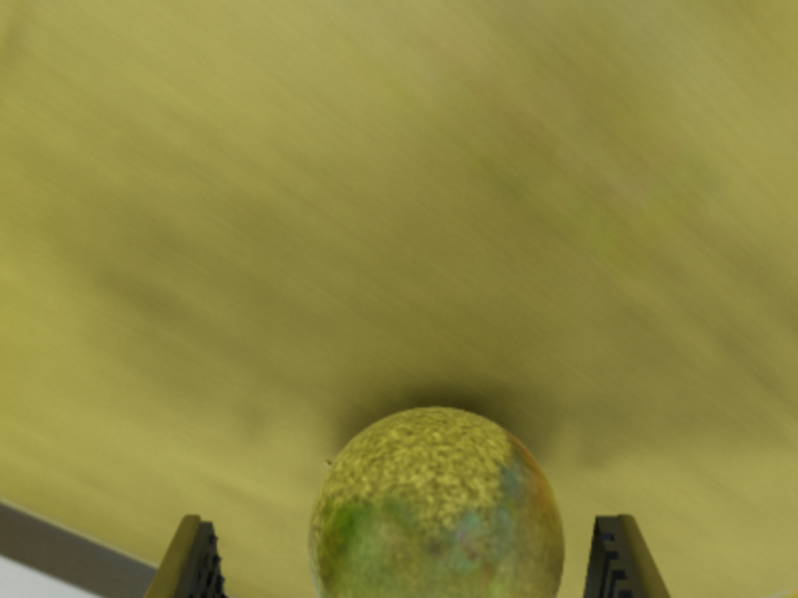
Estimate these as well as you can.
Cam-frame TCP up/down to face the surface at [266, 228] ... up
finger alignment to the surface at [237, 116] (cm; use signs: + is left and down) ... [2.7, -8.3]
the surface at [266, 228] side-to-side offset from the fingertips (cm; count left as positive) ... 2.6
lens-to-surface at [266, 228] distance (cm) ... 12.3
